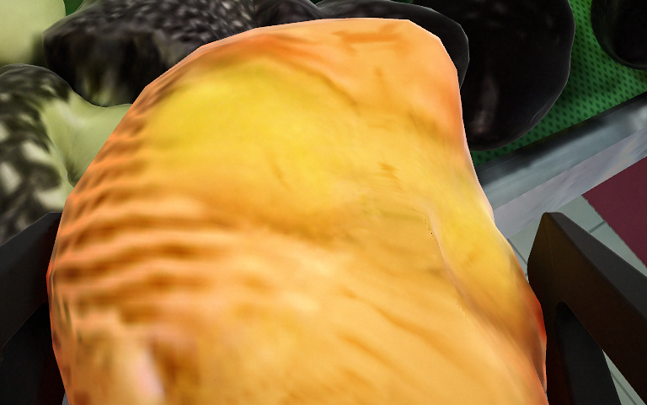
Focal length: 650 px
(1) Need depth of the spot at [284, 327] from the camera.
1. 11 cm
2. 5 cm
3. 7 cm
4. 3 cm
Solution: 3. 7 cm
(2) Is the spot at [82, 290] out past 5 cm from the camera?
1. No
2. Yes
Solution: 2. Yes
(3) How far away does the spot at [617, 361] sit from the point where this was shot?
1. 2 cm
2. 5 cm
3. 4 cm
4. 8 cm
Solution: 4. 8 cm
(4) Please report the distance between the lens and the spot at [538, 62].
1. 28 cm
2. 53 cm
Solution: 1. 28 cm
(5) How far off is the spot at [24, 194] from the spot at [425, 250]?
1. 2 cm
2. 14 cm
3. 4 cm
4. 7 cm
Solution: 2. 14 cm
(6) I'd like to know the distance between the spot at [82, 290] and the spot at [473, 404].
1. 5 cm
2. 3 cm
Solution: 1. 5 cm
(7) How far away does the spot at [24, 194] sit from the point where this was shot?
1. 4 cm
2. 8 cm
3. 18 cm
Solution: 3. 18 cm
